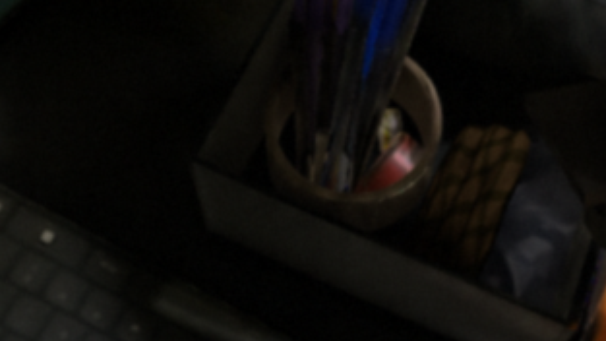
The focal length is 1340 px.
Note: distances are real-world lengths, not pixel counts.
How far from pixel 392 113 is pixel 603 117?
0.708 ft

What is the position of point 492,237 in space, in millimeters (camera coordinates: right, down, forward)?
(91, 32, 645)

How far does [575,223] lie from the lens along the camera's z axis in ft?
2.106

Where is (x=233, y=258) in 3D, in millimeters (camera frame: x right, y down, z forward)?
(-36, 45, 682)

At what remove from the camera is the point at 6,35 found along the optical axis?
727mm

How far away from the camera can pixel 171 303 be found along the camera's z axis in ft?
2.165

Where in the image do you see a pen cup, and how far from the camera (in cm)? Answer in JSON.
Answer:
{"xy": [407, 192], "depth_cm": 65.1}

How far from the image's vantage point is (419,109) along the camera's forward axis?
2.243ft

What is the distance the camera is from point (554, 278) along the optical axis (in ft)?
2.096

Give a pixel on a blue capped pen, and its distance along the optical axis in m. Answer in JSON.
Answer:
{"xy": [347, 74], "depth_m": 0.649}

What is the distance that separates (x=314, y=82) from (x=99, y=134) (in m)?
0.125

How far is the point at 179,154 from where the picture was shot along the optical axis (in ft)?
2.304

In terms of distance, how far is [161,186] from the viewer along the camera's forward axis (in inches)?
27.40

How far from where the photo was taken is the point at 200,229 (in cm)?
68.8
